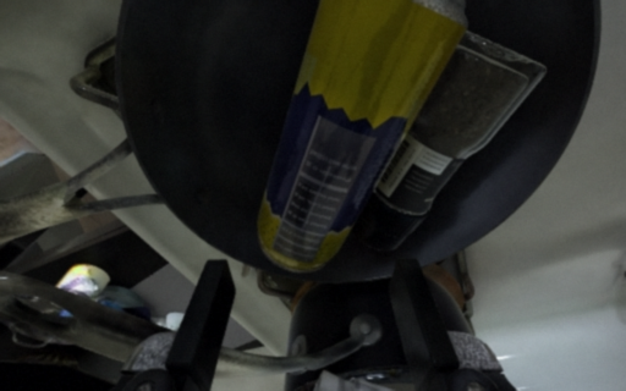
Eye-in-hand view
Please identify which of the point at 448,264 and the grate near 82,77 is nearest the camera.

grate near 82,77

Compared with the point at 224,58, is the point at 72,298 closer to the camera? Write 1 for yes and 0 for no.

1

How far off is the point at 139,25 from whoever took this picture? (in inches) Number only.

4

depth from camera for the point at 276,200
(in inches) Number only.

6

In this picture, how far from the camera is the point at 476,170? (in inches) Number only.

7

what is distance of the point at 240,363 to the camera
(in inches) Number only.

4

